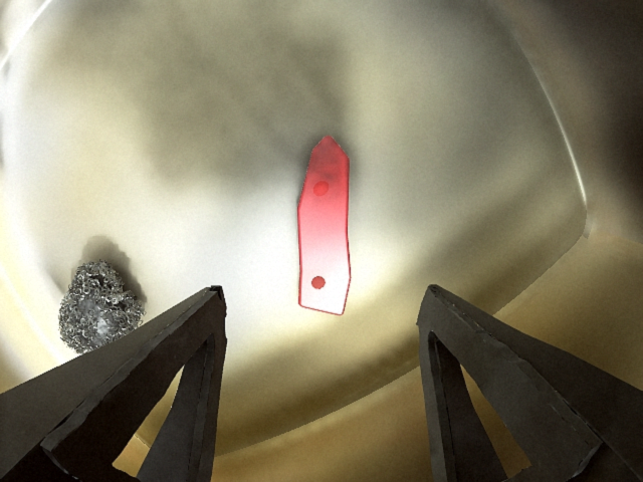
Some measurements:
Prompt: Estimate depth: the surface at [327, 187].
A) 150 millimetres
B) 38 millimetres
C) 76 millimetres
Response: A)

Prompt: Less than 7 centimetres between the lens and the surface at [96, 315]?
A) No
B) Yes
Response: A)

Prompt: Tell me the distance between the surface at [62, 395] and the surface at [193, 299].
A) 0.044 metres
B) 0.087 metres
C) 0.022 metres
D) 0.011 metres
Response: A)

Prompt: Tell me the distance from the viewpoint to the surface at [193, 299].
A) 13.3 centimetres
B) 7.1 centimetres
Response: B)

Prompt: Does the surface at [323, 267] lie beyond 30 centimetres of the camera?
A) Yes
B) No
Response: B)

